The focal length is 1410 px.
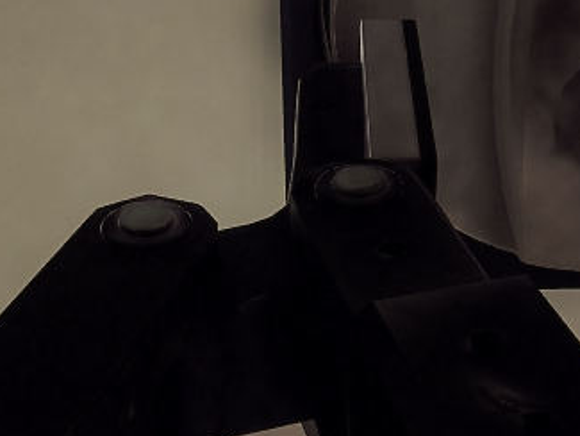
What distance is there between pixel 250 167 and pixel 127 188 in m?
0.018

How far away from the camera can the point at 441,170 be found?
187mm

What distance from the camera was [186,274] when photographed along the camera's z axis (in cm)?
11.3

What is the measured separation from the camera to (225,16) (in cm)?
18.3

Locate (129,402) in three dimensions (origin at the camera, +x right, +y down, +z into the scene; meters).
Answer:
(-0.012, 0.014, 0.105)

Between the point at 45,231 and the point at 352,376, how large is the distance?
3.96 inches

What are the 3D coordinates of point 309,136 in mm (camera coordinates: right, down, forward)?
(2, -8, 144)

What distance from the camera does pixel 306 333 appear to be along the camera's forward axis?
0.399ft

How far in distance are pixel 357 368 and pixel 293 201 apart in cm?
2.0

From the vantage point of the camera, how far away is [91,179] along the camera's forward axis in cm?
19.6

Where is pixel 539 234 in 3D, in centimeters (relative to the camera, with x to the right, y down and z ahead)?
(3.3, 0.2, 18.5)

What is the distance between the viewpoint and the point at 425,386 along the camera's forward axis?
9.2 centimetres

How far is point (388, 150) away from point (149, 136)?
66 mm

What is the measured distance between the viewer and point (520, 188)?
0.179 m

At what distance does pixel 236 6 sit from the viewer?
0.597ft

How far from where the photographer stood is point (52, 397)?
0.100 meters

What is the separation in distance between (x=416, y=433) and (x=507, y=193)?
96 millimetres
